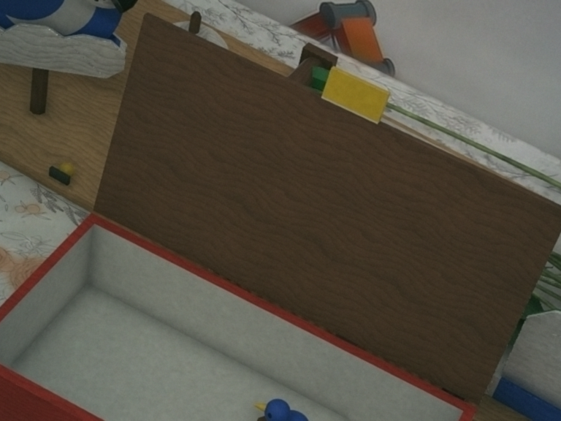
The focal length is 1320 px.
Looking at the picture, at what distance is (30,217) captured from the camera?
112.6 centimetres

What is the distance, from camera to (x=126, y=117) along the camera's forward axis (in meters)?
0.985

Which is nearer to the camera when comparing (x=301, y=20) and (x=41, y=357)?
(x=41, y=357)

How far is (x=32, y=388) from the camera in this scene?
90.0cm

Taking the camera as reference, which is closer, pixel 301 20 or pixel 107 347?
pixel 107 347

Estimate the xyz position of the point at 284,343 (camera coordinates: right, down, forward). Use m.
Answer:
(0.003, 0.100, 1.002)

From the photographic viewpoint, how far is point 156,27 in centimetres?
94.7

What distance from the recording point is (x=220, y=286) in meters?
0.999

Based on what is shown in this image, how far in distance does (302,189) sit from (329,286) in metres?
0.077

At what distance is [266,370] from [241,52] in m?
0.408

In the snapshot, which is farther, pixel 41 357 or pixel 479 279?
pixel 41 357

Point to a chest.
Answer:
(383, 242)

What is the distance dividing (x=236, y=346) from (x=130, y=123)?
0.191 meters

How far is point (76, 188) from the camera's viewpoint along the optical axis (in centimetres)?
114.3

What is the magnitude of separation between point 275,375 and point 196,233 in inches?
5.07

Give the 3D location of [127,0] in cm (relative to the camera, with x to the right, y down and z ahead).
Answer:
(-11.9, -16.4, 103.6)

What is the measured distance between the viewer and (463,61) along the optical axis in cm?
133.0

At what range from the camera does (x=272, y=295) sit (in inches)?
39.14
